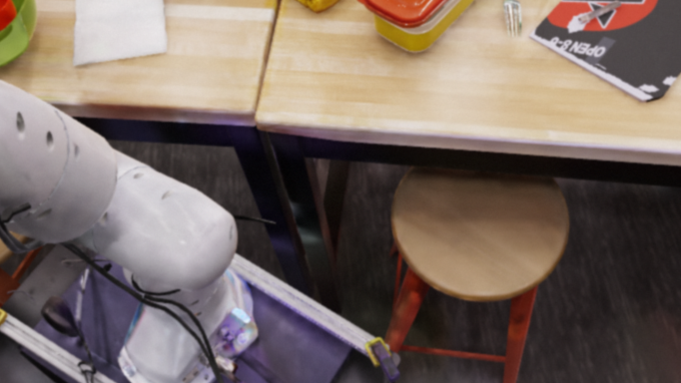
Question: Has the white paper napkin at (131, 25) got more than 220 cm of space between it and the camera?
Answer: no

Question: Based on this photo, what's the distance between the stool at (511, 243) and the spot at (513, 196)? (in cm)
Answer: about 10.0 cm

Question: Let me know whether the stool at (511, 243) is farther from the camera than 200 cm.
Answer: no

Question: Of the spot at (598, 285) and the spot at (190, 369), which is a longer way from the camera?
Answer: the spot at (598, 285)

